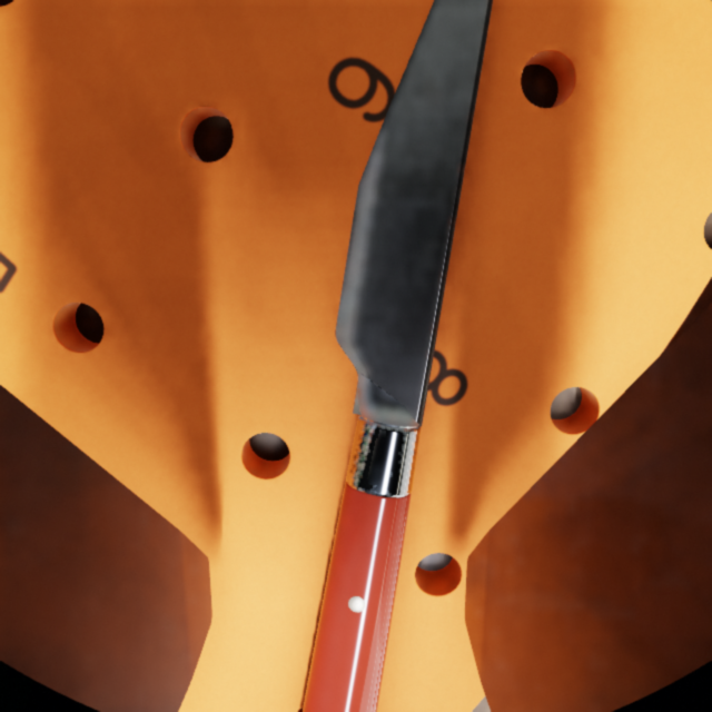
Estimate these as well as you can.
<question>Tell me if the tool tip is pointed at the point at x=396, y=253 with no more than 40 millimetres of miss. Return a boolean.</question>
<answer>False</answer>
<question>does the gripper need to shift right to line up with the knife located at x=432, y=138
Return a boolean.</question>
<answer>True</answer>
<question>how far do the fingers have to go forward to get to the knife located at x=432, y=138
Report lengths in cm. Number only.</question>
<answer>1.6</answer>
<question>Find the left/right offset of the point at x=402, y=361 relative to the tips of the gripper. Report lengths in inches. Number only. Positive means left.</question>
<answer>-0.4</answer>
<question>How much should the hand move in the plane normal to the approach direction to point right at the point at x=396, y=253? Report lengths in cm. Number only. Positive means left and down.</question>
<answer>-1.0, -5.3</answer>
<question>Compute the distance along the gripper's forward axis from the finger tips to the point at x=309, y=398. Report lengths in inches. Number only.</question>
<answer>0.6</answer>
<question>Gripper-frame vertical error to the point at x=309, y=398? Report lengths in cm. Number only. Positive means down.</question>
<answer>-2.7</answer>
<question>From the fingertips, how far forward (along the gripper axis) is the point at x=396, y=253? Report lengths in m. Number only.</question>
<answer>0.015</answer>
